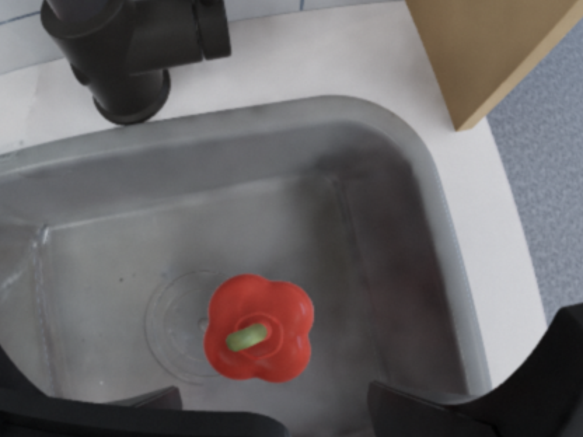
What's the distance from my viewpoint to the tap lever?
5.8 in.
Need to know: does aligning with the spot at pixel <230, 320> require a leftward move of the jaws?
Yes.
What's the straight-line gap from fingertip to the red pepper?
1.0 in.
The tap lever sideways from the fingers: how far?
Left 0.8 in.
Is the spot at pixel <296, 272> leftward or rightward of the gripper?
Right.
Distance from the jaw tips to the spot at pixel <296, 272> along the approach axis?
3.5 in.
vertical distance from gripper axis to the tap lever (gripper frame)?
Up 4.7 in.
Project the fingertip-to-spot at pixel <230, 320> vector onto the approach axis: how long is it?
1.2 in.
